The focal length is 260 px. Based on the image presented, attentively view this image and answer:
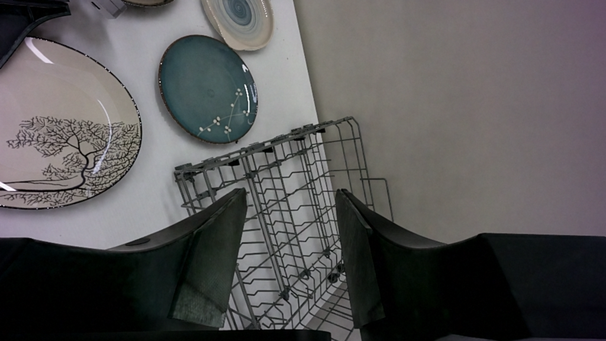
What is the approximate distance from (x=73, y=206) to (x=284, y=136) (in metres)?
0.381

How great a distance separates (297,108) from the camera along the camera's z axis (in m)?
0.745

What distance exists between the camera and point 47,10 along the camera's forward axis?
31.5 centimetres

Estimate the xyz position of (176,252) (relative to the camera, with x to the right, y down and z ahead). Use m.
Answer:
(-0.036, 0.024, 0.075)

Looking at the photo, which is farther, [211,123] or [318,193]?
[318,193]

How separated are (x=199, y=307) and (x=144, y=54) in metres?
0.500

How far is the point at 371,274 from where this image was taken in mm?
82

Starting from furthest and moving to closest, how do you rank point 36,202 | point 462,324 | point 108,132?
1. point 108,132
2. point 36,202
3. point 462,324

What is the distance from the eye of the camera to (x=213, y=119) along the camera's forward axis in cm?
53.6

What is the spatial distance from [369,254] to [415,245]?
22mm

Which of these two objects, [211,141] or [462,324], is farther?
[211,141]

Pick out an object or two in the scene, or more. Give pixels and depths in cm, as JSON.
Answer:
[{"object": "teal plate", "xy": [218, 98], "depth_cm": 54.7}, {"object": "grey wire dish rack", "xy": [186, 173], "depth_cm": 45.9}]

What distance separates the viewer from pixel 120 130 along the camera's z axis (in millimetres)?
386

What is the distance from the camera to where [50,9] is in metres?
0.317

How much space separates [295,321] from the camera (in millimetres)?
712

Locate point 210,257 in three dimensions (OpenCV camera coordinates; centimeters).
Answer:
(-3.4, 3.2, 9.6)

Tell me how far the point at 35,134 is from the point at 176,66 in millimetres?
234

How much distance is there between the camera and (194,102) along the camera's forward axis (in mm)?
507
